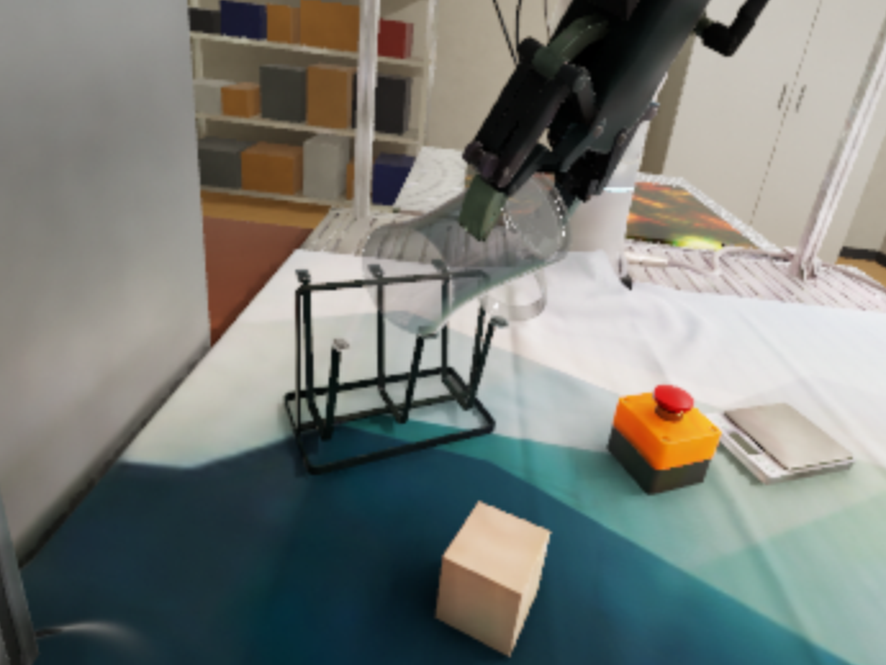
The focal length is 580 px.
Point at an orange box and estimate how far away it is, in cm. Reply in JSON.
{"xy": [645, 450], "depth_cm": 55.8}
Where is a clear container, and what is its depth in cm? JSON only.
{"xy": [419, 288], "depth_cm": 38.6}
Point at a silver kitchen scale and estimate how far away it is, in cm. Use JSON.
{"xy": [779, 440], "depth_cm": 64.0}
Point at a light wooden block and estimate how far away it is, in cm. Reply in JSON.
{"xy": [504, 550], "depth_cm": 40.6}
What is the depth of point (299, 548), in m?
0.460
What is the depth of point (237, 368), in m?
0.672
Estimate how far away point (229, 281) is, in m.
1.009
